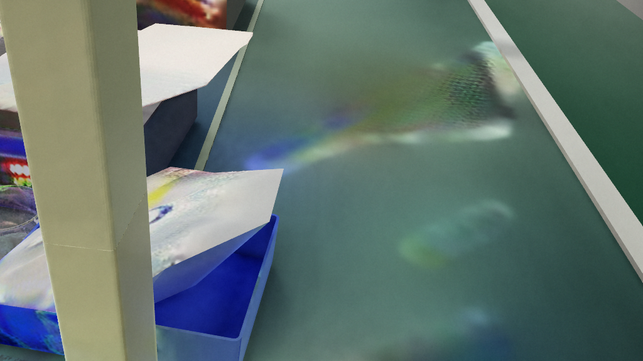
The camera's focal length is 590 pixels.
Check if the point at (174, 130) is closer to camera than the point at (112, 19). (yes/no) no
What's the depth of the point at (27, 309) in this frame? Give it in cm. 43.6 centimeters
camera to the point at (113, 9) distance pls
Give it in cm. 24.6 centimeters
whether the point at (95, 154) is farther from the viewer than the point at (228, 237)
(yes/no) no
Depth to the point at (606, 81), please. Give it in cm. 111.2 centimeters
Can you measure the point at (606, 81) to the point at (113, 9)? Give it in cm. 107.6 centimeters
